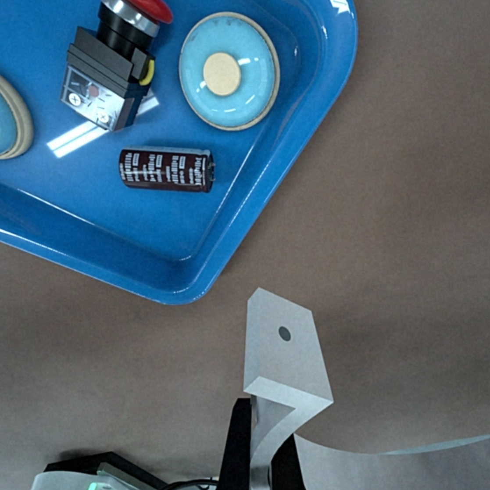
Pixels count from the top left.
From the wrist camera, does the light blue bell @ column 235, row 46 show up left or right of the gripper? Use a full sentence.
To center on the light blue bell @ column 235, row 46, the arm must translate left.

In which direction and by how much should the end effector translate sideways to align with the maroon electrolytic capacitor @ column 162, row 166? Roughly is fine. Use a full sentence.
Seen from the wrist camera, the maroon electrolytic capacitor @ column 162, row 166 is offset from the fingertips by 7 cm to the left.

Tell me how much farther the gripper must advance to line up with the light blue bell @ column 235, row 46. Roughly is fine. Use a full sentence.
The axial distance from the jaws to the light blue bell @ column 235, row 46 is 7 cm.

In the wrist cam, what up/down offset separates the end effector's pointing axis from the maroon electrolytic capacitor @ column 162, row 166? Roughly is fine. Use a full sentence.
In the wrist view, the vertical jog that puts the tool tip in line with the maroon electrolytic capacitor @ column 162, row 166 is 10 cm up.

Tell me the up/down offset of the light blue bell @ column 235, row 46 relative to the end effector's line of sight in the wrist image. Roughly is fine. Use a full sentence.
The end-effector-frame vertical offset from the gripper line to the light blue bell @ column 235, row 46 comes out to 17 cm up.

